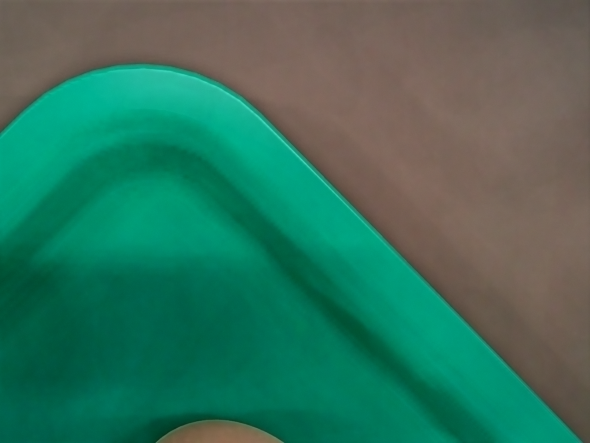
What's the camera's distance to pixel 513,229?
A. 17.8 cm
B. 27.7 cm
A.
What's the depth to pixel 183,25?
A. 16.0 cm
B. 10.5 cm
A.
What distance is pixel 128,411 from the camera at?
A. 16.5 cm
B. 33.6 cm
C. 8.1 cm
A.
Looking at this photo, what's the depth of pixel 500,205?
A. 17.7 cm
B. 153.6 cm
C. 74.7 cm
D. 36.3 cm
A.
Work out whether pixel 15,359 or pixel 22,127 is the more distant one.
A. pixel 15,359
B. pixel 22,127
A.
If I'm looking through this camera, how far away is pixel 125,56?
A. 8.4 cm
B. 15.9 cm
B.
How far apart are pixel 513,229 and pixel 22,127 in real space, point to point?
A. 12.3 cm
B. 24.8 cm
A.
